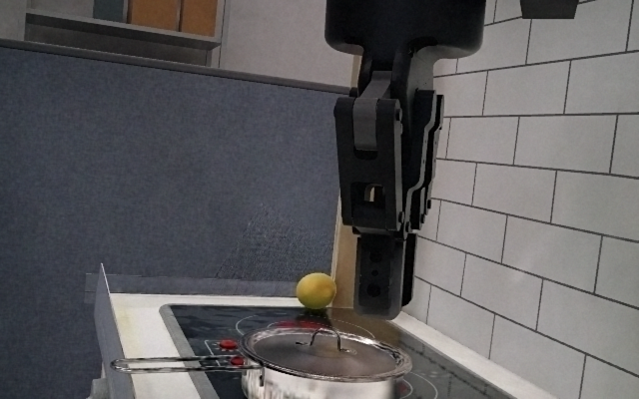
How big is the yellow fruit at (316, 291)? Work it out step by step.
Physical span ~ 3.5 cm
Edge pixels: (296, 291), (336, 291)
Span in the image = 336 - 296 = 40 px
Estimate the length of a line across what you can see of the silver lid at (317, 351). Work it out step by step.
Physical span ~ 9.6 cm
Edge pixels: (238, 342), (412, 363)
Span in the image = sqrt((412 - 238)**2 + (363 - 342)**2) = 175 px
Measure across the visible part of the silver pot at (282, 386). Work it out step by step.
Physical span ~ 12.9 cm
Edge pixels: (153, 357), (401, 392)
Span in the image = sqrt((401 - 153)**2 + (392 - 357)**2) = 250 px
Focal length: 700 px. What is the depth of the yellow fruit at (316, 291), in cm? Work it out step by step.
Depth = focal length * physical span / span in the image = 700 * 3.5 / 40 = 61.2 cm
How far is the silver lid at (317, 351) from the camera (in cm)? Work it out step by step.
Depth = focal length * physical span / span in the image = 700 * 9.6 / 175 = 38.4 cm
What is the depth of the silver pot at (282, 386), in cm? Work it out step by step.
Depth = focal length * physical span / span in the image = 700 * 12.9 / 250 = 36.1 cm
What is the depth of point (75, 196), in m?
0.743
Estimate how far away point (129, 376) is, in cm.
31.6
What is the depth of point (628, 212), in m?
0.414
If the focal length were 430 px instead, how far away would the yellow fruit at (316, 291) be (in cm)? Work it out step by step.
Depth = focal length * physical span / span in the image = 430 * 3.5 / 40 = 37.6 cm
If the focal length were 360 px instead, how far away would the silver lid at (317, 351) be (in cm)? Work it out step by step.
Depth = focal length * physical span / span in the image = 360 * 9.6 / 175 = 19.7 cm
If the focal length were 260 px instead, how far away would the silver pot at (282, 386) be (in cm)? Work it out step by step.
Depth = focal length * physical span / span in the image = 260 * 12.9 / 250 = 13.4 cm
